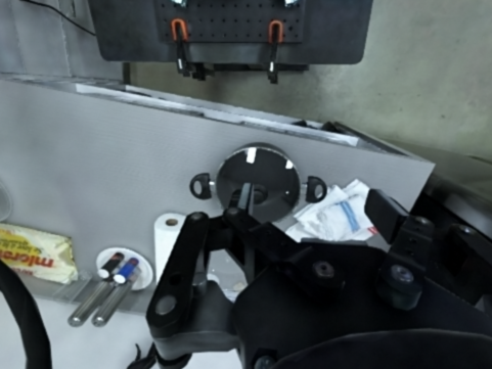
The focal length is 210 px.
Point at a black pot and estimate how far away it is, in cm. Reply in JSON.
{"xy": [307, 191], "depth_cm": 58.5}
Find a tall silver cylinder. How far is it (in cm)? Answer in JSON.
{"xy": [108, 306], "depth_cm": 70.6}
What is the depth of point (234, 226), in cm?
10.1
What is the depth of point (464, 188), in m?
0.629
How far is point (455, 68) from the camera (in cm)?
132.9
